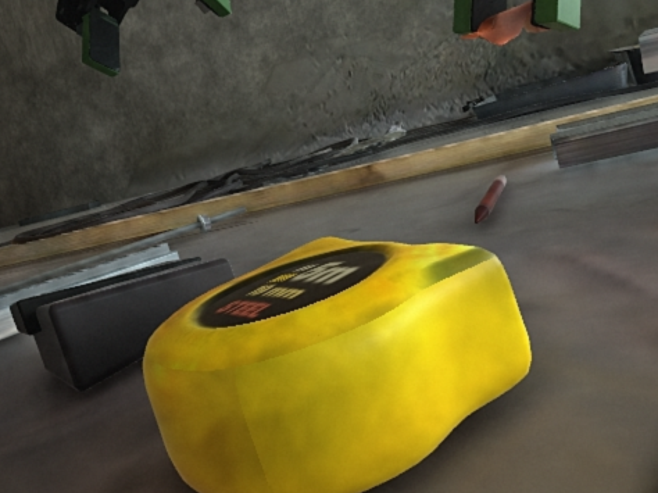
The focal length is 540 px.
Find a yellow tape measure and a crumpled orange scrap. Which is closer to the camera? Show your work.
Yellow tape measure: pixel (442, 339), depth: about 9.7 cm
Crumpled orange scrap: pixel (512, 24), depth: about 17.6 cm
Comparison: 9.7 < 17.6
Closer: yellow tape measure
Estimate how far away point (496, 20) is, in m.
0.179
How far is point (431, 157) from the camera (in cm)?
47.2
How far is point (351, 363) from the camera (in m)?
0.087
